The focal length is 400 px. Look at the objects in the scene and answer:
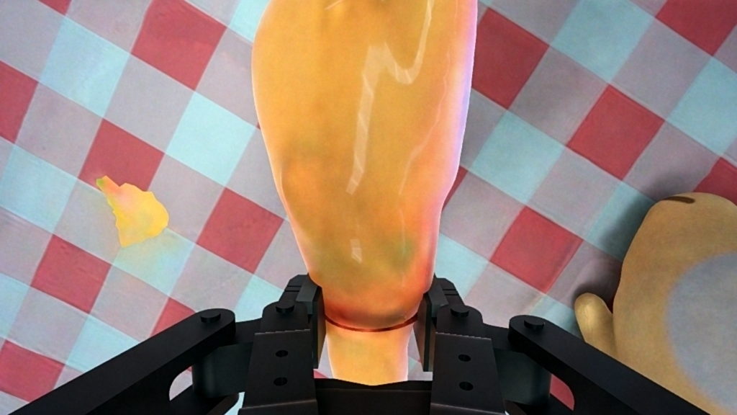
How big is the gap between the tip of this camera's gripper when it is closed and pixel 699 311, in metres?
0.140

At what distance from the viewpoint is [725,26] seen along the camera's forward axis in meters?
0.218

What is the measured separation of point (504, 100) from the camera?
0.228 m

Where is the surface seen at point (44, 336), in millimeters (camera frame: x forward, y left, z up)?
(260, 209, -83)

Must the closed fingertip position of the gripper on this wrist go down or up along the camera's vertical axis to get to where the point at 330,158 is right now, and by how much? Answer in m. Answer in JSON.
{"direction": "up", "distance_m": 0.045}

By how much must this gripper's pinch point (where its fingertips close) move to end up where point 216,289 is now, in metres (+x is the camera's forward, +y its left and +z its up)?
(0.102, 0.096, -0.019)

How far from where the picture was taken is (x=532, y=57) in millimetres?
223

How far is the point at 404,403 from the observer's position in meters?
0.076

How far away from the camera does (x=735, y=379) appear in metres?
0.158

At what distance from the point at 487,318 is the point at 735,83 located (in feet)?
0.631

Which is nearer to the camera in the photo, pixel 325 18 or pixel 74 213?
pixel 325 18

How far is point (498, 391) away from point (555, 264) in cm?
19.7

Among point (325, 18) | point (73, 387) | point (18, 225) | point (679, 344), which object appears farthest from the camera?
point (18, 225)

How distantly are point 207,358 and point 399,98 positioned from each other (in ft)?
0.266

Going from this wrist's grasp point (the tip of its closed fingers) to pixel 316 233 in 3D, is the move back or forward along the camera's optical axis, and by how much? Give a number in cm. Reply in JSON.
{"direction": "back", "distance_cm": 3.4}

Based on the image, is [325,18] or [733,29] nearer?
[325,18]

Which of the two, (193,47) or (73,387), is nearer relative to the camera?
(73,387)

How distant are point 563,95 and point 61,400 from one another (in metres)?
0.246

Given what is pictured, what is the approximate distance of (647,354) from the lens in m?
0.185

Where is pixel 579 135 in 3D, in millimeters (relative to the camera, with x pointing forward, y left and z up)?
(232, -121, 41)

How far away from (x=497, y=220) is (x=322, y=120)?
0.553 feet

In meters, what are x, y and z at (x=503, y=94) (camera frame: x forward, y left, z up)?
(0.228, -0.076, 0.064)

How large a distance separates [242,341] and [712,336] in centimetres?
18.4

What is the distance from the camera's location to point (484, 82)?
227 mm

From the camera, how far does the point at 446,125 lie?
0.108m

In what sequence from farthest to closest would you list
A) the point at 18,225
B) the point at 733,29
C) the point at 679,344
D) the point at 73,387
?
the point at 18,225 → the point at 733,29 → the point at 679,344 → the point at 73,387

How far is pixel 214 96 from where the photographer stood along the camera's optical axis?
23.1 centimetres
